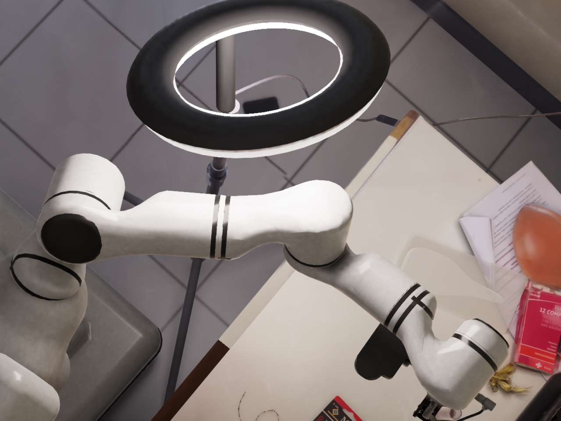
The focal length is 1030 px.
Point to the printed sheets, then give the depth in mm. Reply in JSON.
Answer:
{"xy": [494, 235], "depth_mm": 1602}

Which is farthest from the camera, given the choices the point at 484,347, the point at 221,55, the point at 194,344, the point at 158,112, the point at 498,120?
the point at 498,120

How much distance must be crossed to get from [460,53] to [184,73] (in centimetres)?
71.1

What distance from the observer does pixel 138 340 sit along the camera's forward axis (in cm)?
212.6

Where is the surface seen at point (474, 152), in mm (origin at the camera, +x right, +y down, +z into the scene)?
(489, -147, 2609)

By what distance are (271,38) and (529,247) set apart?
4.000 feet

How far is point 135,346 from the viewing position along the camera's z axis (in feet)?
6.967

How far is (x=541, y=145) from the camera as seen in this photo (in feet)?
8.630

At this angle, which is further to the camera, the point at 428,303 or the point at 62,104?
the point at 62,104

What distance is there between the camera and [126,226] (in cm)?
107.6

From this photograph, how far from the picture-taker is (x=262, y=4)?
106.4 centimetres

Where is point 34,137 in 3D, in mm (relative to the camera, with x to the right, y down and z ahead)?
(-596, -178, 2503)

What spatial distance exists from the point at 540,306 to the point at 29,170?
137.6cm

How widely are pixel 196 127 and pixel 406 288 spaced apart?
0.961ft

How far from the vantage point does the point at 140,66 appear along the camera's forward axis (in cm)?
100.6

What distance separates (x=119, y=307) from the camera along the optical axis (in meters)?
2.140

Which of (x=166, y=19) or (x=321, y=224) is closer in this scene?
(x=321, y=224)

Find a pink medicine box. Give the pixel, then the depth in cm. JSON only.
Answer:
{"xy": [541, 347], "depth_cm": 155.8}

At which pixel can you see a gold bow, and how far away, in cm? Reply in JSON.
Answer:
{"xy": [495, 378], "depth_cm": 155.0}

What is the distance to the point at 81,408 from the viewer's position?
2.089 m
